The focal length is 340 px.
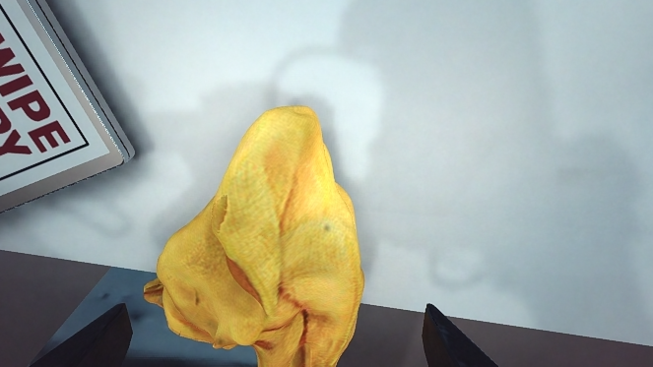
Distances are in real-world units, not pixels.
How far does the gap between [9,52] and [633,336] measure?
0.400 meters

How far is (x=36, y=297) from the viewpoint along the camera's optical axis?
1.093m

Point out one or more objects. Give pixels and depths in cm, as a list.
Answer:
- yellow rag [275, 211]: 13.8 cm

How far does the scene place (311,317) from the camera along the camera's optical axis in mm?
173

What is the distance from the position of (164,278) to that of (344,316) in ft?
0.304

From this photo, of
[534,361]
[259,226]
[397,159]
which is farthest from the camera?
[534,361]

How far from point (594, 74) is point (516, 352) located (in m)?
1.413

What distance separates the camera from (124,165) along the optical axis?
7.16 inches

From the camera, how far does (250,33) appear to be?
162 millimetres

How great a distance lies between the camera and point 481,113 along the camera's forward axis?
0.182 metres

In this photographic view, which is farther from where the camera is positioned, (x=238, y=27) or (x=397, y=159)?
(x=397, y=159)

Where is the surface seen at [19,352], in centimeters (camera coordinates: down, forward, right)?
(61.1, 117.4, -111.0)

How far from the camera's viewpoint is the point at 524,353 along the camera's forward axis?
1.285 meters

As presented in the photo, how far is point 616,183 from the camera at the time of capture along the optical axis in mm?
201

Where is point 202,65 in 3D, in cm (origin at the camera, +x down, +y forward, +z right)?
(-5.9, 16.6, -6.2)

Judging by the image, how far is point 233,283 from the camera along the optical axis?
0.158m

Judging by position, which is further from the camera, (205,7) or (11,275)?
(11,275)
